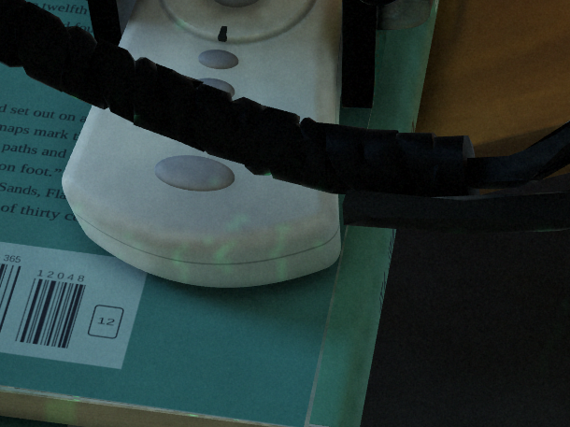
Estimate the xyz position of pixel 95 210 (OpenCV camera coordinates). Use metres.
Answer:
(-0.040, -0.001, 0.453)

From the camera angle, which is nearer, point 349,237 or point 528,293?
point 349,237

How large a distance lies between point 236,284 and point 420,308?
1.014 ft

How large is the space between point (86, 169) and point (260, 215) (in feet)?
0.13

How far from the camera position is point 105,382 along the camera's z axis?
460 mm

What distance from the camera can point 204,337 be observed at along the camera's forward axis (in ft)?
1.53

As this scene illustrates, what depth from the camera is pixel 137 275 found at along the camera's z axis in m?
0.48

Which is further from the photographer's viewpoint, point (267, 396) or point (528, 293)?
point (528, 293)

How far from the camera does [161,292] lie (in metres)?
0.47

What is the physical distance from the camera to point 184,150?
454 millimetres

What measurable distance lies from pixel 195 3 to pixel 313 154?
0.582 feet

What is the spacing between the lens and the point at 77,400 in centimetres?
45.9

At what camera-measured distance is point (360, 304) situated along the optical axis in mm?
468

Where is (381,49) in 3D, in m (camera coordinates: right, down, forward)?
(0.022, -0.038, 0.490)

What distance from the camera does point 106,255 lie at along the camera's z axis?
0.48m

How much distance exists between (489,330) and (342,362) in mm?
309

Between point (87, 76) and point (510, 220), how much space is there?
0.06 meters

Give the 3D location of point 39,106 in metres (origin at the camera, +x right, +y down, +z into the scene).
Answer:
(-0.059, -0.026, 0.506)

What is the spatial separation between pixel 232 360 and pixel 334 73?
0.07 metres

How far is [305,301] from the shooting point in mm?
469

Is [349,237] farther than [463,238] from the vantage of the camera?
No

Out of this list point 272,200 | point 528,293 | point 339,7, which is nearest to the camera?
point 272,200

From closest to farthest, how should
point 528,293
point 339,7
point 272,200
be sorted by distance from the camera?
point 272,200, point 339,7, point 528,293
